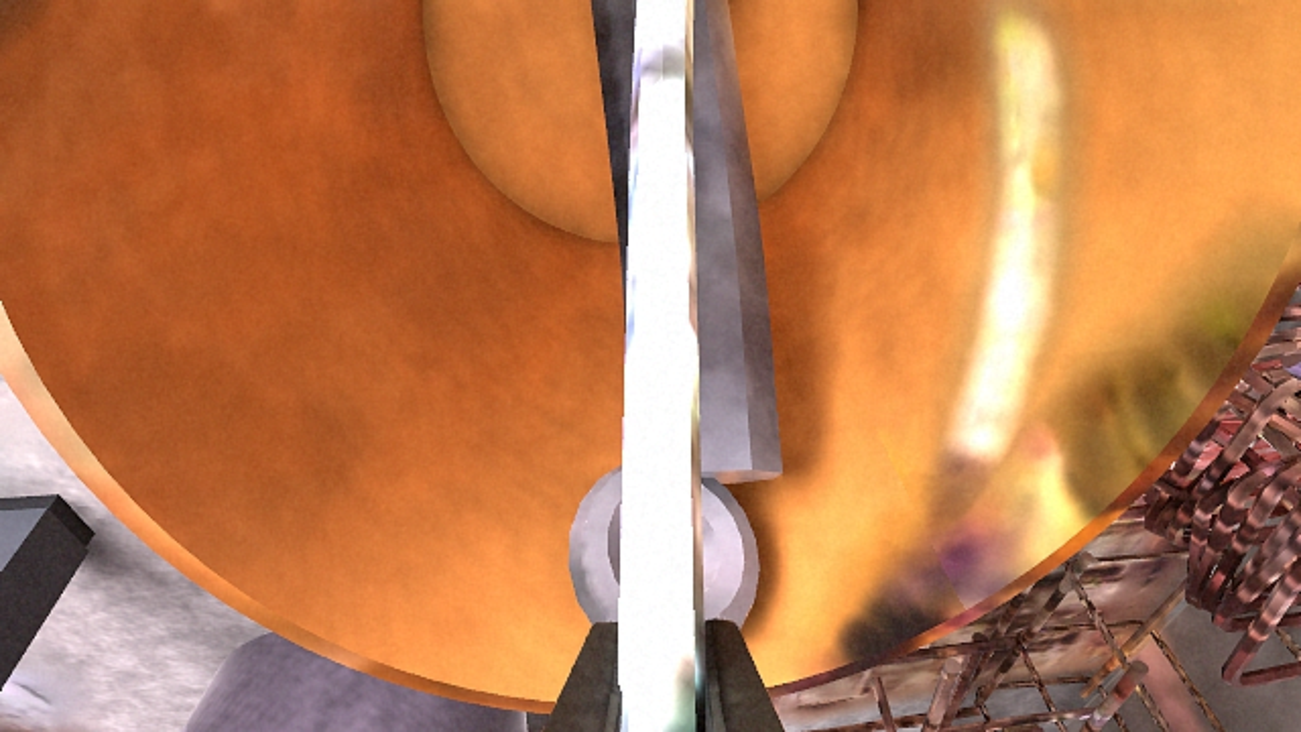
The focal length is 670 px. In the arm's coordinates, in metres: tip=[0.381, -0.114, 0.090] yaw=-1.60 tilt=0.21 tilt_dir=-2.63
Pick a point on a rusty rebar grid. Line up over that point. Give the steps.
Rusty rebar grid: pixel (940, 706)
Where the gripper would land: (621, 235)
Gap right in the image ≈ 0.177 m
Gap up in the image ≈ -0.291 m
Image right, in the arm's axes = (cos(yaw), sin(yaw)) = (cos(-1.60), sin(-1.60)) = (-0.029, -1.000)
Image up, in the arm's axes = (-sin(yaw), cos(yaw)) = (1.000, -0.029)
Move = gap right * image right + gap up * image up = 0.177 * (-0.029, -1.000) + (-0.291) * (1.000, -0.029) = (-0.296, -0.169) m
New position = tip + move = (0.381, -0.114) + (-0.296, -0.169) = (0.085, -0.283) m
Length of the move = sqrt((-0.296)^2 + (-0.169)^2) = 0.341 m
Already lined up (within 0.02 m)? 0.341 >= 0.02, so no
